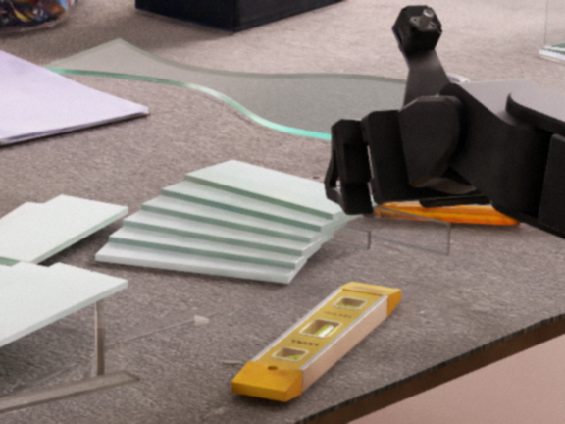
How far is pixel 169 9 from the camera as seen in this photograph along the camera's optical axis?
9.039 feet

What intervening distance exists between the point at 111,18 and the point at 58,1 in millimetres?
68

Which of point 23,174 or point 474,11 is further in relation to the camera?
point 474,11

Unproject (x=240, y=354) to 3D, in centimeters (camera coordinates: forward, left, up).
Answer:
(183.3, 2.9, -9.9)

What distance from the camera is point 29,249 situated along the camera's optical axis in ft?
6.514

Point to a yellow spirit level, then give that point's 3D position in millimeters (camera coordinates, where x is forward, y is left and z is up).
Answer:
(302,369), at (1762, -13, -105)

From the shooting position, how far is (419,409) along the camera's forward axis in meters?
3.718

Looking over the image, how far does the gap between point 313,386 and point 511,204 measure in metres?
0.185

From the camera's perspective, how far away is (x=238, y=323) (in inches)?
74.52

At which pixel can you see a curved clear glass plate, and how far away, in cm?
(269, 95), 246.2 cm

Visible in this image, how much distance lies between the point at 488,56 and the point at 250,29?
9.98 inches

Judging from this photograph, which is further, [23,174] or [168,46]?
[168,46]

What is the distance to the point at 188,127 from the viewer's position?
2.373 m

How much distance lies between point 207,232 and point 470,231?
0.221 metres

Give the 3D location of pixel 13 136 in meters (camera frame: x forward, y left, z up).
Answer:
(2.308, 0.235, 0.065)

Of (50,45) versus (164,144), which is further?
(50,45)

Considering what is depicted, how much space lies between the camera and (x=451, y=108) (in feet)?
5.784

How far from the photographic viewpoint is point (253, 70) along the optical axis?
2.571 meters

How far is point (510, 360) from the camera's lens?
3913 mm
